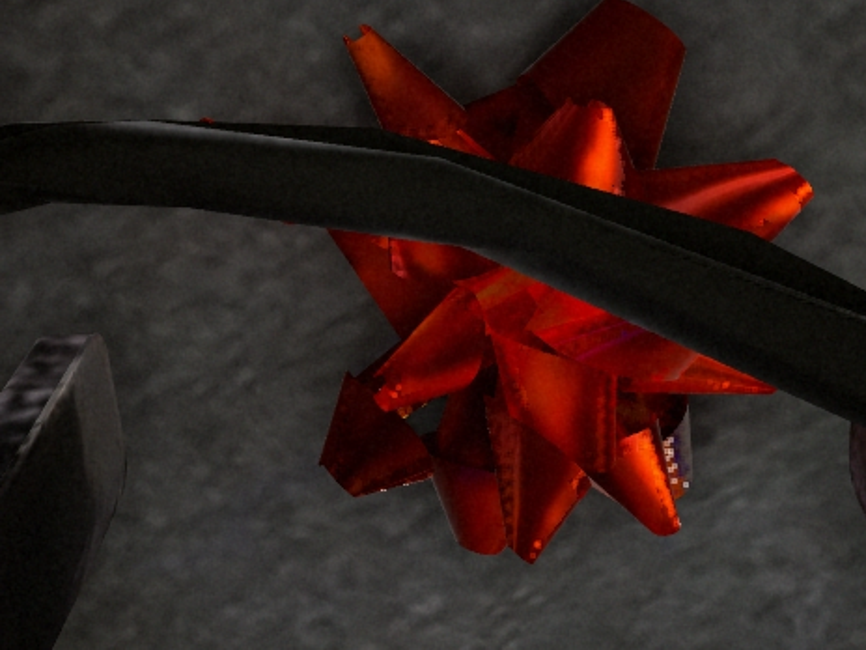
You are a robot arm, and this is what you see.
Input: Tell me if the spot at pixel 790,628 is further right than the fingers. Reply YES or NO.
Output: YES
Input: gripper axis vs the spot at pixel 325,279: inside 40 millimeters? Reply YES or NO.
Output: YES
Input: how far do I still have to push forward to be even with the spot at pixel 325,279
(in millimeters) Use a full sentence.
Output: Ignoring sideways offset, the spot at pixel 325,279 is ahead of the fingertips along the tool axis by 9 millimeters.
Input: How far forward must the end effector still travel before its fingertips draw even with the spot at pixel 790,628, in millimeters? Use a full sentence.
Output: Along the tool axis, the spot at pixel 790,628 sits beyond the tool tip by 12 millimeters.
Input: Give the up/down error between the gripper's forward axis and the spot at pixel 790,628, measured in the wrist camera view. (in millimeters) Use a full sentence.
Output: Relative to where the jaws point in the wrist view, the spot at pixel 790,628 is 56 millimeters down.
